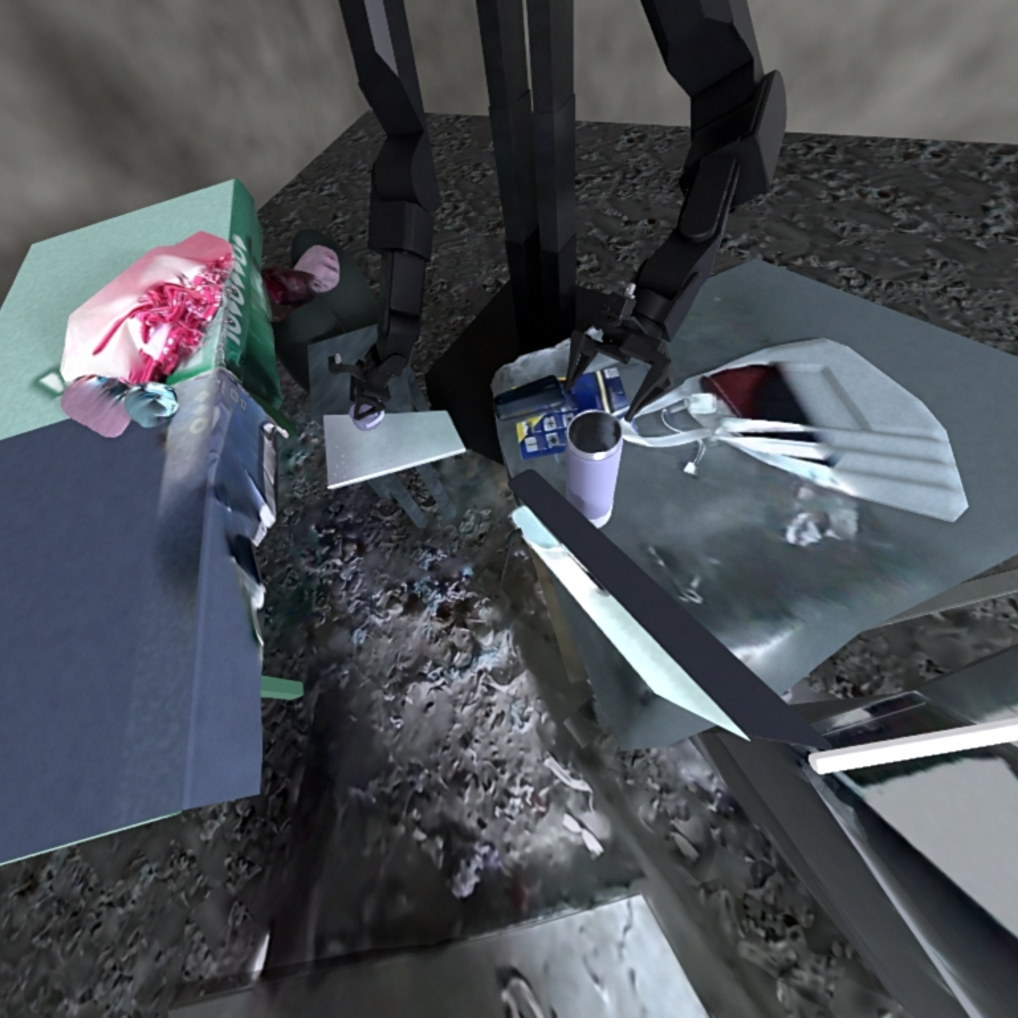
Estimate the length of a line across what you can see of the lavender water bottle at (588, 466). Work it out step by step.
Real span ≈ 6.5 cm
Edge pixels: (566, 463), (617, 471)
Apparent span = √((617 − 566)² + (471 − 463)²) = 52 px
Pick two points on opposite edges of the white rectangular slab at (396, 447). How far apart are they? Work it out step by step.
Real span ≈ 33.1 cm
Edge pixels: (326, 452), (462, 443)
Apparent span = √((462 − 326)² + (452 − 443)²) = 136 px
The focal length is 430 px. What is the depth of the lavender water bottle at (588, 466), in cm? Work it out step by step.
Distance = focal length × real span / apparent span = 430 × 6.5 / 52 = 53.8 cm
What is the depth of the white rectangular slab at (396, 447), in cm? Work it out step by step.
Distance = focal length × real span / apparent span = 430 × 33.1 / 136 = 104.7 cm
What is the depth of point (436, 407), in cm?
132.9
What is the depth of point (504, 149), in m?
0.838
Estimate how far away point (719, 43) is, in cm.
55.2
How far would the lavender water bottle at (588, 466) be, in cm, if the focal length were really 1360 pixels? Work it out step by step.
Distance = focal length × real span / apparent span = 1360 × 6.5 / 52 = 170.0 cm
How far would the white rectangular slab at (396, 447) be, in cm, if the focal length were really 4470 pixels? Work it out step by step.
Distance = focal length × real span / apparent span = 4470 × 33.1 / 136 = 1087.9 cm
